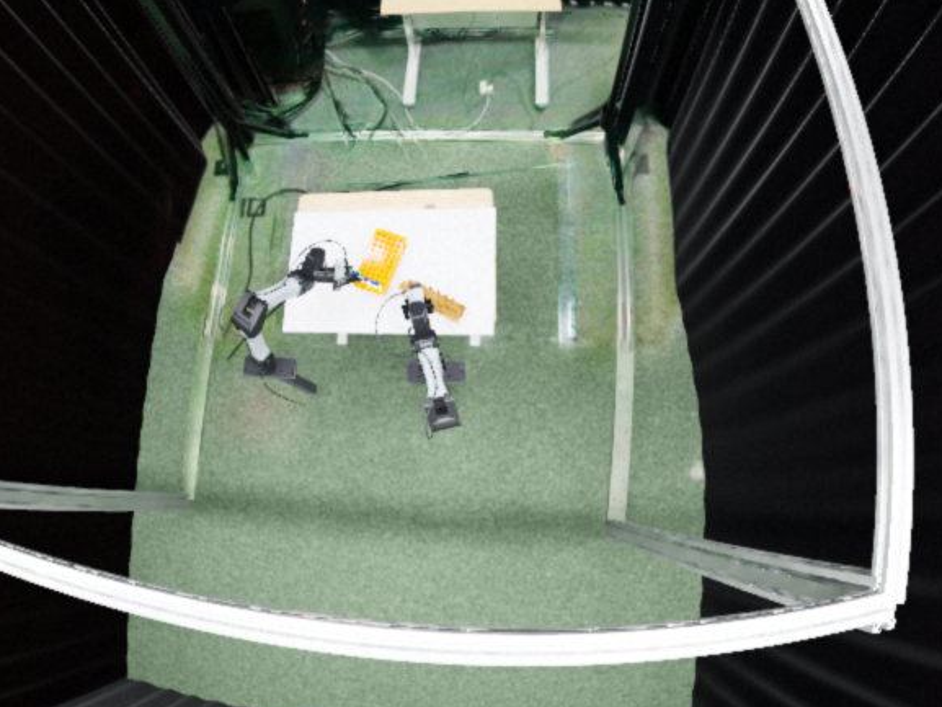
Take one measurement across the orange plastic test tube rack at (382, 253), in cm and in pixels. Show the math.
Actual span ≈ 24.4 cm
Edges: (368, 292), (393, 233)
Span in the image = sqrt((393 - 368)^2 + (292 - 233)^2) = 64 px
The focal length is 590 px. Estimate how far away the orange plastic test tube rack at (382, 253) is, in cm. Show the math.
Distance = focal length * actual span / span in the image = 590 * 24.4 / 64 = 224.9 cm
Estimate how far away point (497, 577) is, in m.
2.321
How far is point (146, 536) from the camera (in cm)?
256.7
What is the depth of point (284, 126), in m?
3.244
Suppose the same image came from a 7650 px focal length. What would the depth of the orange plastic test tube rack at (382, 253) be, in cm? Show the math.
Distance = focal length * actual span / span in the image = 7650 * 24.4 / 64 = 2916.6 cm
